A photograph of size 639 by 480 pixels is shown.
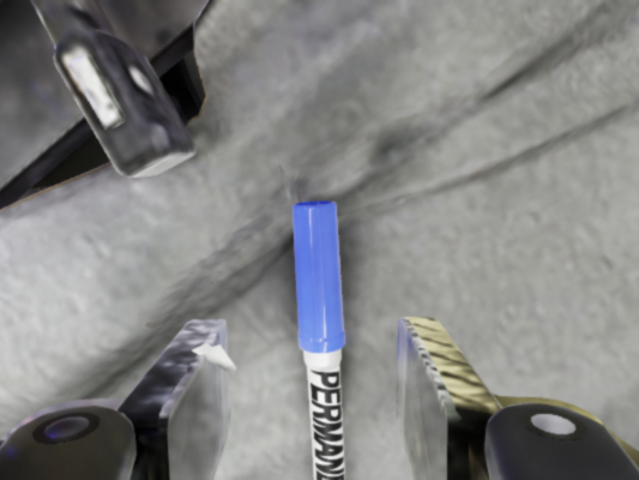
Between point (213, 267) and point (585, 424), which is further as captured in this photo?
point (213, 267)

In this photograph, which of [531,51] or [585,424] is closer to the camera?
[585,424]

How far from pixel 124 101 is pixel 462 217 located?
0.109 metres

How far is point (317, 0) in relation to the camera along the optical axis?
14.0cm

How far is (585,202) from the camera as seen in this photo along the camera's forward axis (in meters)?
0.167

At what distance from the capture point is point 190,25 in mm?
151

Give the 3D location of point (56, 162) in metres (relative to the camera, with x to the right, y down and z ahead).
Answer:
(-0.092, -0.027, 0.171)

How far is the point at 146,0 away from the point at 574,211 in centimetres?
15.6

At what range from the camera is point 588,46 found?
147mm

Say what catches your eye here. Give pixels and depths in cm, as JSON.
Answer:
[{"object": "blue marker", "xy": [331, 469], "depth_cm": 16.2}]

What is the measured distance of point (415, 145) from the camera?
0.162 m

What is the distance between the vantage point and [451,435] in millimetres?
55

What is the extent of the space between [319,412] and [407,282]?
0.053 meters

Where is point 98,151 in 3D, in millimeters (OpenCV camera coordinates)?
(-182, -73, 402)

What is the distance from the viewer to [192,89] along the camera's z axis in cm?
19.0

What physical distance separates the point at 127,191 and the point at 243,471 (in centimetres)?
10.4

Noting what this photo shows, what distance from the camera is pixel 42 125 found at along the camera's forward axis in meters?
0.156

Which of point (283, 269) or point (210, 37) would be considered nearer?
point (210, 37)
